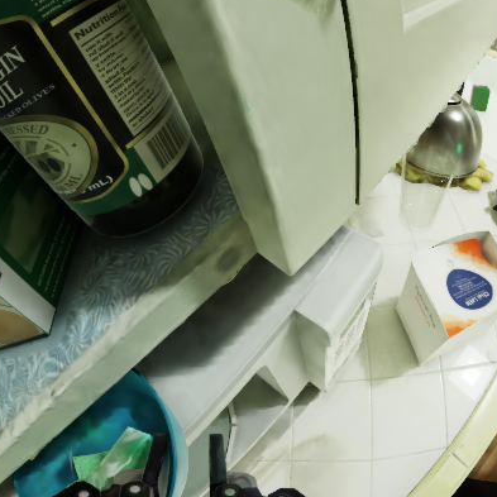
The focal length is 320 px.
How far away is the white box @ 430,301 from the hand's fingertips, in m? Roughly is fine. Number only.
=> 0.30
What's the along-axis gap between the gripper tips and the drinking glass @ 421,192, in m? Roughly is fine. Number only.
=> 0.26
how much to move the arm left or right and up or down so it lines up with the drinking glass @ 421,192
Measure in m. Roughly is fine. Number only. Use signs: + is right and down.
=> +0.32, -0.18
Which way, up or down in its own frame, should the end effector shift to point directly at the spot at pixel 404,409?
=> down
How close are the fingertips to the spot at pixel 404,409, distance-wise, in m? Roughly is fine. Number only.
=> 0.35
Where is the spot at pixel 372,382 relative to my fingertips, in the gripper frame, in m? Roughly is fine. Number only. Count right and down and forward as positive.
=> +0.24, +0.09, +0.23
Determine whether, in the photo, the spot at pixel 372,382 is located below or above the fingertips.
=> above
